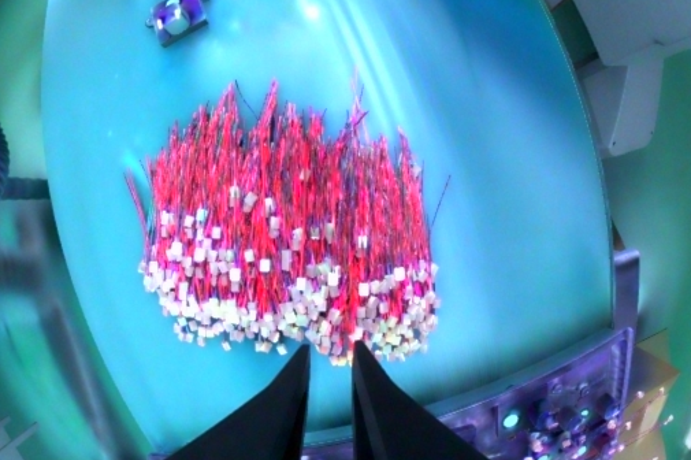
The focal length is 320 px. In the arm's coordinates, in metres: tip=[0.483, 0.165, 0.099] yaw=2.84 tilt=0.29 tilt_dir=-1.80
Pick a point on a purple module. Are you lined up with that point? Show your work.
Purple module: at (168, 23)
Going straight down, the gripper lands at: (335, 308)
Offset right in the image ≈ -0.104 m
Offset up in the image ≈ 0.159 m
Image right, in the arm's axes = (cos(yaw), sin(yaw)) = (cos(2.84), sin(2.84)) = (-0.955, 0.297)
Image up, in the arm's axes = (-sin(yaw), cos(yaw)) = (-0.297, -0.955)
Move = offset right × image right + offset up × image up = -0.104 × (-0.955, 0.297) + 0.159 × (-0.297, -0.955) = (0.052, -0.183) m
Goal = tip + move = (0.483, 0.165) + (0.052, -0.183) = (0.535, -0.018) m
Distance to move = √(0.052² + (-0.183)²) = 0.190 m
Lined up (within 0.02 m)? 0.190 ≥ 0.02, so no
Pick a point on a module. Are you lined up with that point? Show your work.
Module: at (597, 397)
Going straight down, the gripper lands at: (335, 308)
Offset right in the image ≈ 0.206 m
Offset up in the image ≈ -0.081 m
Image right, in the arm's axes = (cos(yaw), sin(yaw)) = (cos(2.84), sin(2.84)) = (-0.955, 0.297)
Image up, in the arm's axes = (-sin(yaw), cos(yaw)) = (-0.297, -0.955)
Move = offset right × image right + offset up × image up = 0.206 × (-0.955, 0.297) + (-0.081) × (-0.297, -0.955) = (-0.173, 0.139) m
Goal = tip + move = (0.483, 0.165) + (-0.173, 0.139) = (0.310, 0.304) m
Distance to move = √((-0.173)² + 0.139²) = 0.222 m
Lined up (within 0.02 m)? 0.222 ≥ 0.02, so no
